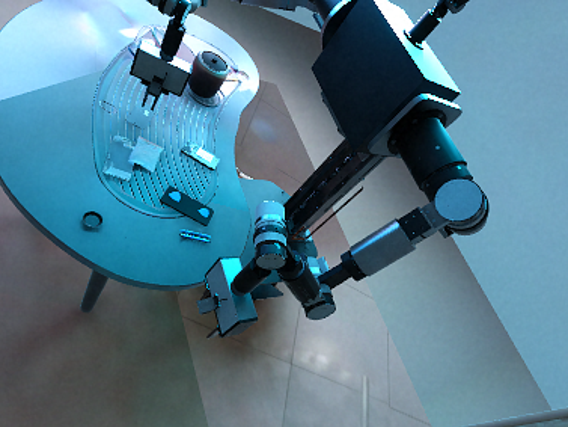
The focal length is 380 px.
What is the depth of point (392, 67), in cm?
92.5
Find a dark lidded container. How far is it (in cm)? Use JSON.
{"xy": [210, 77], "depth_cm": 123.4}
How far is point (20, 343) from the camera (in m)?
1.241
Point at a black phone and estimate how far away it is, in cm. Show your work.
Position in the image: (186, 204)
Opposite edges: (164, 193), (210, 218)
Size in the image = √((210 - 164)² + (218 - 193)²) = 52 px
Real size ≈ 13.9 cm
Depth = focal length · real size / size in the image = 380 · 13.9 / 52 = 101.6 cm
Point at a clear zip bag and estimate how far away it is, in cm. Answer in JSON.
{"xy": [148, 159], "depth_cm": 104.1}
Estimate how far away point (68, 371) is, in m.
1.271
